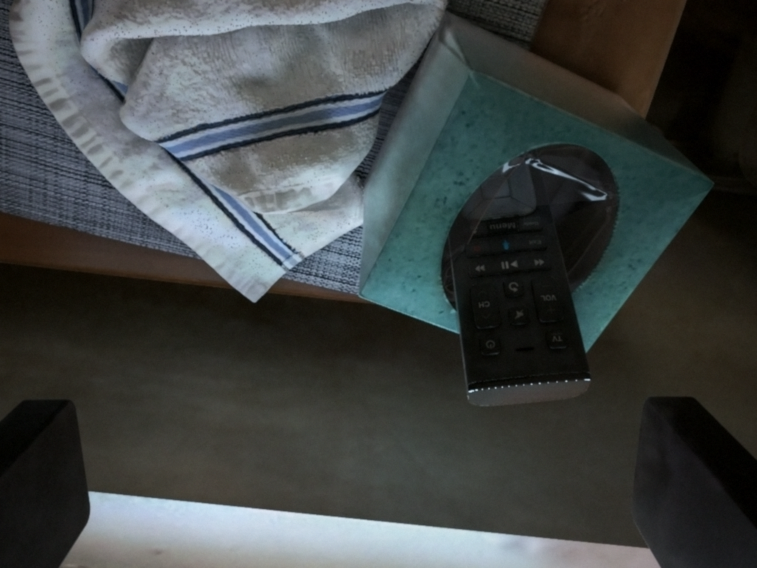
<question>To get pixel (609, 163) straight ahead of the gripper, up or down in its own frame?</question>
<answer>up</answer>
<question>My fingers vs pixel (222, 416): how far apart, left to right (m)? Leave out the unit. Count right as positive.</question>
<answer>-0.10</answer>
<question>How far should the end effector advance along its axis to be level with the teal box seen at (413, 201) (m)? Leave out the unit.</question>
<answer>0.17</answer>
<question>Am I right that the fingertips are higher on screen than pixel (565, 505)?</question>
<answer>yes</answer>
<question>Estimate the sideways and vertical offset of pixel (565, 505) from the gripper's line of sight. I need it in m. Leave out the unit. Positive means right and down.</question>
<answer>(+0.13, +0.22)</answer>
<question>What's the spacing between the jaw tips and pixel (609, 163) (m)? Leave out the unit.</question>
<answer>0.19</answer>
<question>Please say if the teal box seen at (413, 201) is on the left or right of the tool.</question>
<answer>right</answer>
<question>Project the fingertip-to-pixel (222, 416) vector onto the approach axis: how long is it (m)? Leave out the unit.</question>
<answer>0.31</answer>
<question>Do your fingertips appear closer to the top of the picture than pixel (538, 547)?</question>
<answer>yes</answer>
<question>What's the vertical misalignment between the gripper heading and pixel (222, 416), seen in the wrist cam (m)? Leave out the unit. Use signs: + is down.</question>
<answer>+0.17</answer>
